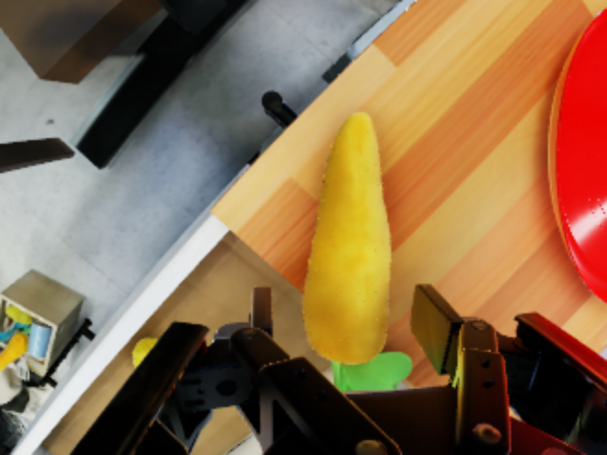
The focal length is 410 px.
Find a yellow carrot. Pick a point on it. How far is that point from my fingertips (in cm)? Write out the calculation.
Where the fingertips would meet: pixel (341, 301), depth ~ 17.1 cm
Yellow carrot: pixel (336, 297), depth ~ 16.0 cm
Forward = object depth - fingertip depth = 16.0 - 17.1 = -1.1 cm
Right of the fingertips ~ -0.4 cm
Down from the fingertips ~ -0.2 cm
Straight-line distance = sqrt(forward**2 + right**2 + down**2) = sqrt((-1.1)**2 + (-0.4)**2 + (-0.2)**2) = 1.2 cm
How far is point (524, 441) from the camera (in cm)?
7.3
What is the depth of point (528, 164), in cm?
17.2
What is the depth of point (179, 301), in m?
0.29
